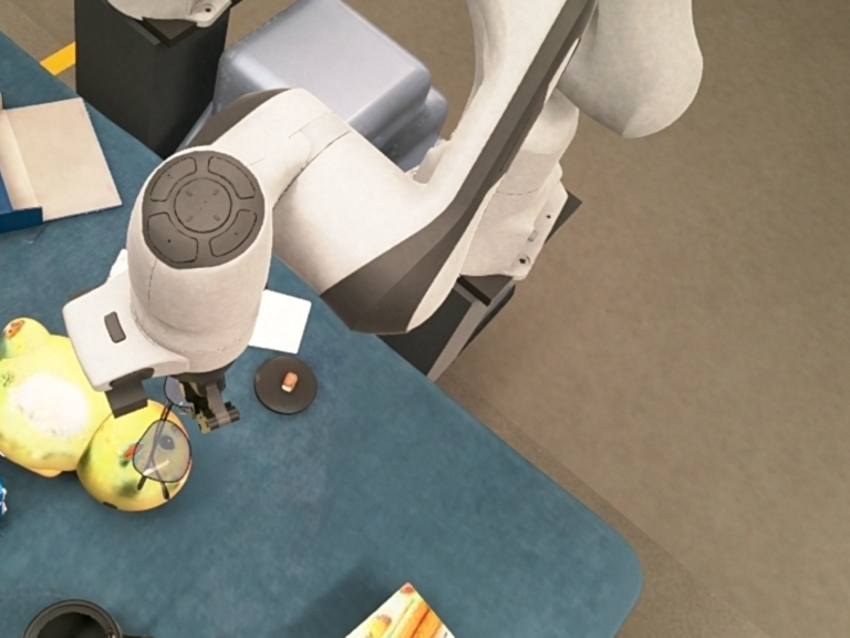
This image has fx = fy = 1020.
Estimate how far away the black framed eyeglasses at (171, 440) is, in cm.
89.5
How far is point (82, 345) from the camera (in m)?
0.685
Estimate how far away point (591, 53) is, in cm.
85.3
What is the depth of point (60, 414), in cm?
88.6
